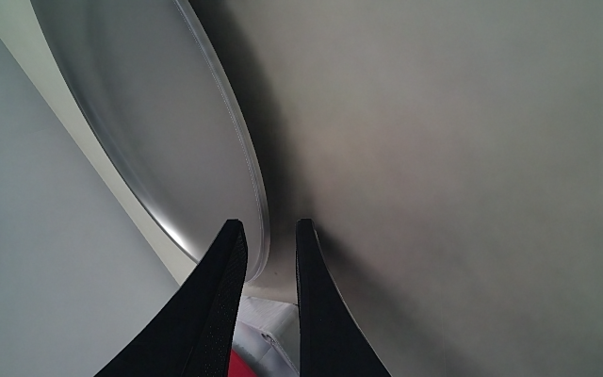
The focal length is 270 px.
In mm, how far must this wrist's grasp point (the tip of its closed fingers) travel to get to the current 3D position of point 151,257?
376

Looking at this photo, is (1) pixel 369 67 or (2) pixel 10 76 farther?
(2) pixel 10 76

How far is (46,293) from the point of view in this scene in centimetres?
33.7

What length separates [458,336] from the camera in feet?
0.278

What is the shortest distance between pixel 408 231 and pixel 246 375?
115mm

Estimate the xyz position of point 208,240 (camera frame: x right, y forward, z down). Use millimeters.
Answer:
(-67, 194, 38)

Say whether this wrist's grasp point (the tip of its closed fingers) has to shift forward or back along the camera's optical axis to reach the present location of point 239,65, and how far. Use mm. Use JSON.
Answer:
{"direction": "back", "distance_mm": 22}

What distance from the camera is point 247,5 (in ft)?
0.248

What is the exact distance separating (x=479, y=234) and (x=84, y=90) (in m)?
0.253

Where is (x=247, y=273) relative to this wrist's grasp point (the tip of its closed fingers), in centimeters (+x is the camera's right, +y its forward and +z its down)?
(-1.6, 3.2, 2.6)

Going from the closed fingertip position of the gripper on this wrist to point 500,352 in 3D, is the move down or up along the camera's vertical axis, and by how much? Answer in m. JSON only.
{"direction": "down", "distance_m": 0.028}

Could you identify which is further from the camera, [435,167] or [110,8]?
[110,8]

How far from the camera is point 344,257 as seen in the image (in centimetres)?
10.4

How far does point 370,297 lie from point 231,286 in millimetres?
53

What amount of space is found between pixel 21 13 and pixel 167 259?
0.295 meters

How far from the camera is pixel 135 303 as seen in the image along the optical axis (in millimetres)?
381

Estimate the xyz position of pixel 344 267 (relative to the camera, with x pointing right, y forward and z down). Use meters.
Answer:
(0.017, 0.107, 0.031)

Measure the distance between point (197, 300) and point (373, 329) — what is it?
3.05 inches

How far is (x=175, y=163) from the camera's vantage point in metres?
0.170

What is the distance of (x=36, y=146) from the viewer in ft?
1.224

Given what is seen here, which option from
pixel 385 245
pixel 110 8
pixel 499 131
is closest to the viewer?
pixel 499 131

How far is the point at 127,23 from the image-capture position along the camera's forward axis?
0.123 metres

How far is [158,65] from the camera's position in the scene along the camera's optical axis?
0.123m

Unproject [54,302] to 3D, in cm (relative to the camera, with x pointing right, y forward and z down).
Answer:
(-31.0, 33.8, 14.2)

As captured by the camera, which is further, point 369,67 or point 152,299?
point 152,299

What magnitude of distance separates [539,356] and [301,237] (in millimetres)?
71

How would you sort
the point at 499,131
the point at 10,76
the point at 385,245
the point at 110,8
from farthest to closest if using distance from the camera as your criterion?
1. the point at 10,76
2. the point at 110,8
3. the point at 385,245
4. the point at 499,131
